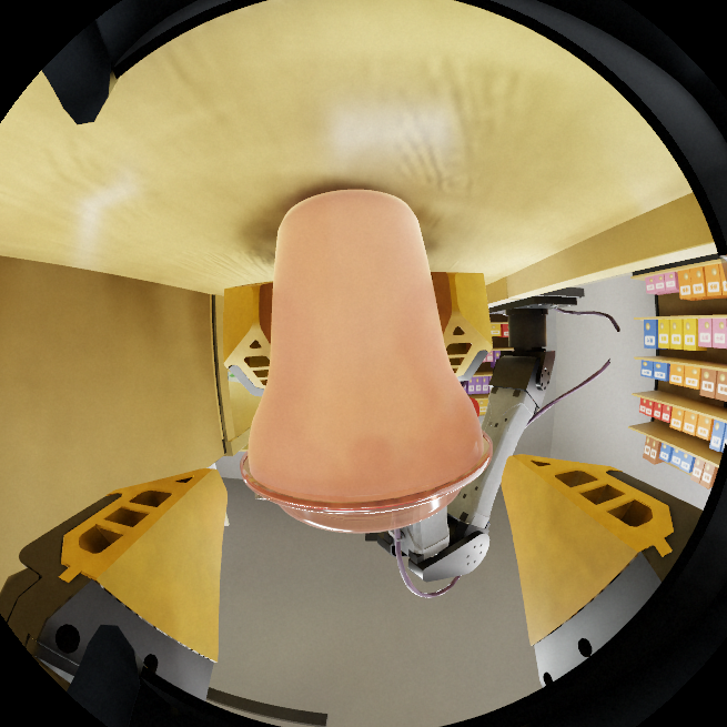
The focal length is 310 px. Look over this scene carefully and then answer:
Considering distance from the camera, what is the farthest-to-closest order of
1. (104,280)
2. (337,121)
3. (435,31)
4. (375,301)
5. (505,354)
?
(505,354) > (104,280) > (375,301) > (337,121) > (435,31)

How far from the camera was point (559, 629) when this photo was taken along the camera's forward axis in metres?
0.046

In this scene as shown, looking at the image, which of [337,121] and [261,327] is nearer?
[337,121]

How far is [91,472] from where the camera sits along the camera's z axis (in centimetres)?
10.6

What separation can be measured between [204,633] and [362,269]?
113 millimetres

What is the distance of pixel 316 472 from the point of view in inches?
2.68

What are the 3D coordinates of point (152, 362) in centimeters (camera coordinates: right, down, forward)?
(-13.7, -0.1, 16.7)

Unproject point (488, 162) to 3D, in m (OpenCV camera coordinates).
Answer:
(0.033, -0.054, 0.065)

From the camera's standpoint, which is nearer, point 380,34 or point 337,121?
point 380,34

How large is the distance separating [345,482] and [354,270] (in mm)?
53

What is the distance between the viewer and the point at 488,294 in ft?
0.878

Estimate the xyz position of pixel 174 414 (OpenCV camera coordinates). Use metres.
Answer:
(-0.134, 0.036, 0.188)

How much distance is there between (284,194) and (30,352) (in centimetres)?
12.9

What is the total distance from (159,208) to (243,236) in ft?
0.148

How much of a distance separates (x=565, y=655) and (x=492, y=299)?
0.876ft

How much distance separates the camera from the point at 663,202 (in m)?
0.058

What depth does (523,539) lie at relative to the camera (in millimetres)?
75

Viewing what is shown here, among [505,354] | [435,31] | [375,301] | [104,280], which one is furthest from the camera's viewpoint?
[505,354]

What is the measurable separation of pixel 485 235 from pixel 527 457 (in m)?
0.100

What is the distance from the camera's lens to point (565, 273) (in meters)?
0.138

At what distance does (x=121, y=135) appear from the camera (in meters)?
0.037

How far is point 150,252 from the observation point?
0.112 metres

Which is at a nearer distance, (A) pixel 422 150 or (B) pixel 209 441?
(A) pixel 422 150
